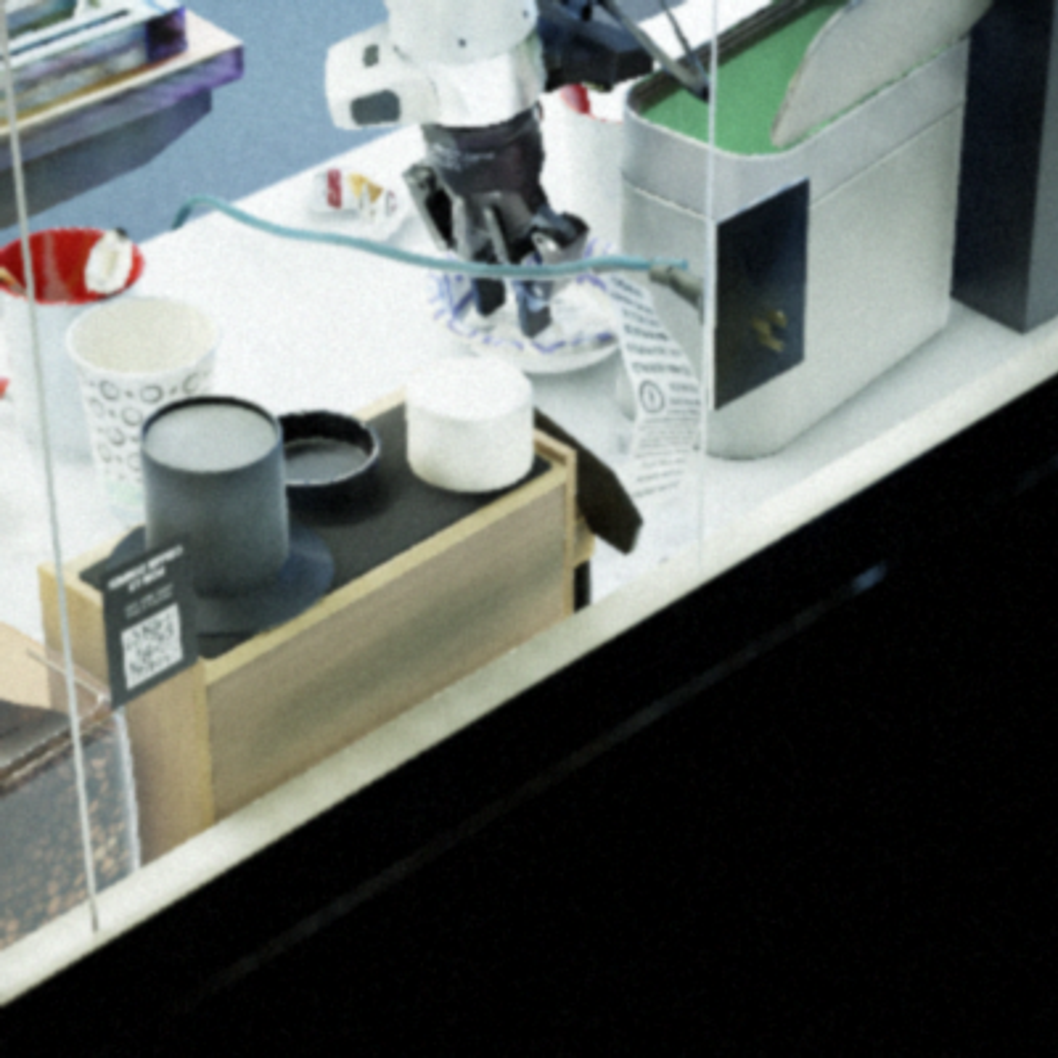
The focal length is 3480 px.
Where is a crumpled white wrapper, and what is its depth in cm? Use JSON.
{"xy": [331, 186], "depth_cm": 234.7}
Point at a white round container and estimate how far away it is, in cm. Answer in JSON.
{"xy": [488, 448], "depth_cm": 174.5}
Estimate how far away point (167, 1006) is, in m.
1.583
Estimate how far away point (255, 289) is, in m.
2.274
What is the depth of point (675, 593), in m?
1.851
